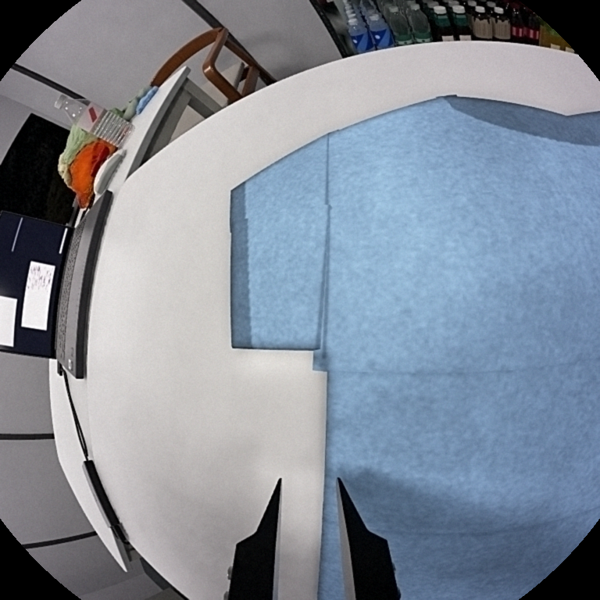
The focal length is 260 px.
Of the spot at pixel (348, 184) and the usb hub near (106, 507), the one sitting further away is the usb hub near (106, 507).
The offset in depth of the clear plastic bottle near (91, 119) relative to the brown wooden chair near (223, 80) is -12.5 in.
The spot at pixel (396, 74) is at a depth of 4.8 in.
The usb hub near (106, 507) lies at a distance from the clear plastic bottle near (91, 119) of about 28.4 in.
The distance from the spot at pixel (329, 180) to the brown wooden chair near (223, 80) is 35.8 in.
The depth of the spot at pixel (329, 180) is 5.0 in.
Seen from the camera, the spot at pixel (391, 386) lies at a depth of 3.8 in.
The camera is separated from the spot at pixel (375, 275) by 4.2 in.
